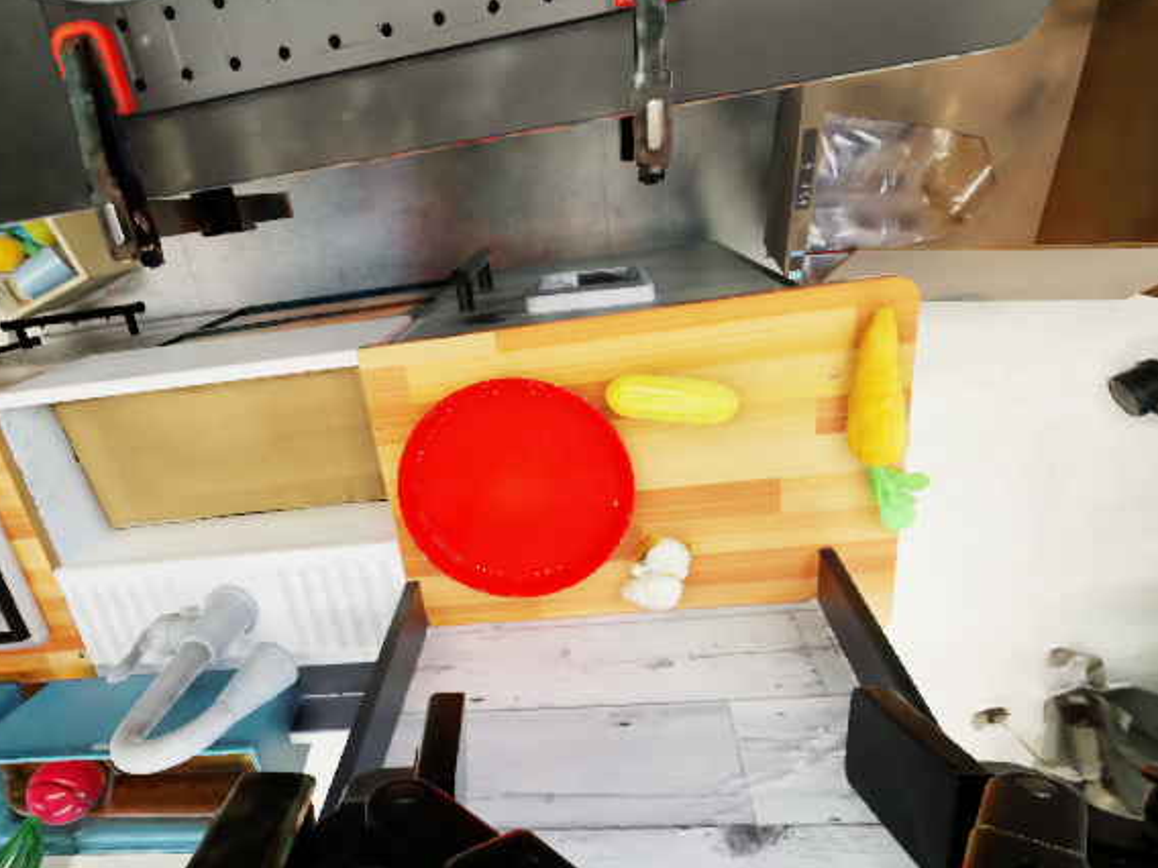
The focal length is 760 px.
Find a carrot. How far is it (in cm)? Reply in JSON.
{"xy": [879, 371], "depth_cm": 50.8}
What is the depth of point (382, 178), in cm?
103.2
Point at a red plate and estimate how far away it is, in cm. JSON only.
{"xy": [490, 496], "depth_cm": 60.4}
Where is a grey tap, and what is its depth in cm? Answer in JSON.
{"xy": [139, 758], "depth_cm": 47.8}
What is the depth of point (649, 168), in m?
0.339
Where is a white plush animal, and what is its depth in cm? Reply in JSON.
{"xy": [665, 585], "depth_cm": 59.0}
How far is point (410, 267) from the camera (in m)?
1.080
